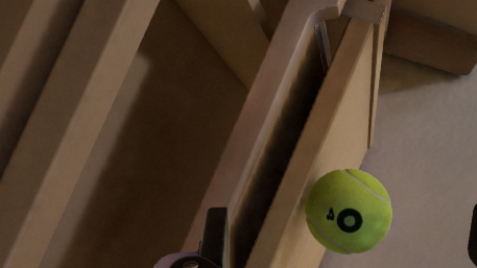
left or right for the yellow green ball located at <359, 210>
right
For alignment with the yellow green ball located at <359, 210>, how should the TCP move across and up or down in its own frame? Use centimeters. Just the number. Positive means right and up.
4.1, -6.0
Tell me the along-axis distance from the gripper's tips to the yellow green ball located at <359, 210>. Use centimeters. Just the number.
12.9
